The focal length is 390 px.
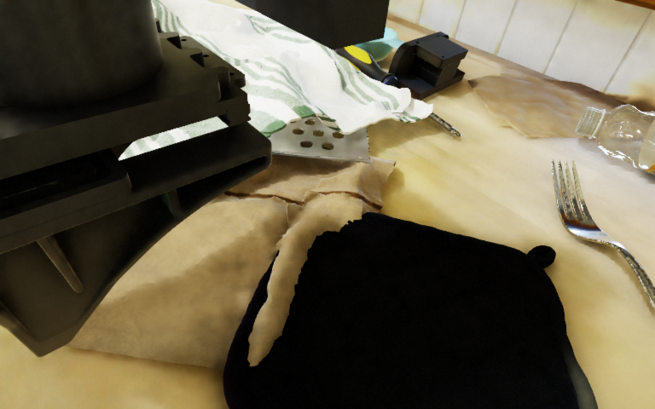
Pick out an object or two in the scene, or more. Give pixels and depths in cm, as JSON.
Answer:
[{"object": "fork", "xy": [576, 229], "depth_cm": 28.3}]

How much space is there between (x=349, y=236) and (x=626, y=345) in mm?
166

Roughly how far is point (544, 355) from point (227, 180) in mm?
177

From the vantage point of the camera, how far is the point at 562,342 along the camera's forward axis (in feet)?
0.666

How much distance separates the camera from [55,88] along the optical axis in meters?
0.103

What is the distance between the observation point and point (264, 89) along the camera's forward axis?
31.9cm

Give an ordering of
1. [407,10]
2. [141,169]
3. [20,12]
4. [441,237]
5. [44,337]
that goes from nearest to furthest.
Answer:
[20,12]
[141,169]
[44,337]
[441,237]
[407,10]

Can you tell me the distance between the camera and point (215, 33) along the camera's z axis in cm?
51.4

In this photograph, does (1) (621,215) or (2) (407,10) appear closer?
(1) (621,215)

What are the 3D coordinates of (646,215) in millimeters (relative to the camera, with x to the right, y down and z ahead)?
(253, 8, 309)

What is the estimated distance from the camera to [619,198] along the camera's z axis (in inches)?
12.68

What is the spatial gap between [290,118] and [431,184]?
12.6cm

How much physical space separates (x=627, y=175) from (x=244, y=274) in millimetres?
349

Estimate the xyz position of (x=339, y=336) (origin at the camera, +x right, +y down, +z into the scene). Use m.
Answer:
(0.006, 0.065, 0.192)

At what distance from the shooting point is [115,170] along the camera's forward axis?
0.114m

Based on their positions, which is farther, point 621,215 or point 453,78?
point 453,78

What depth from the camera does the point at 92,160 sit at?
4.73 inches

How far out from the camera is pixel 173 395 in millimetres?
176
